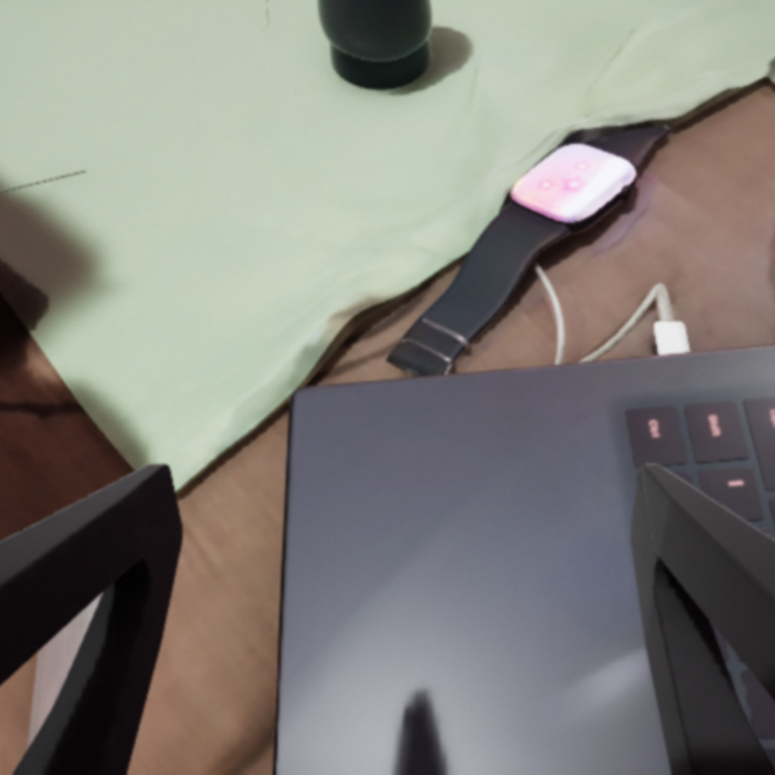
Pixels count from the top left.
1. Am I closer to the smartwatch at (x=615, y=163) or to the spot at (x=312, y=745)?
The spot at (x=312, y=745)
2. What's the remaining forward stroke to the white charging cable located at (x=669, y=331)? Round it.
15 centimetres
3. In the gripper's own frame, what is the left/right and up/down move toward the spot at (x=588, y=21)? Round it.
7 centimetres right and 2 centimetres up
4. How far does the arm still need to advance before the fingertips are even with the spot at (x=588, y=21)? Round it.
34 centimetres
5. What translation of the gripper, in its own frame, lands the fingertips on the spot at (x=617, y=28)? Round it.
9 centimetres right, 2 centimetres up and 33 centimetres forward
6. Do I correct left or right to get aligned with the white charging cable located at (x=669, y=331)?
Right
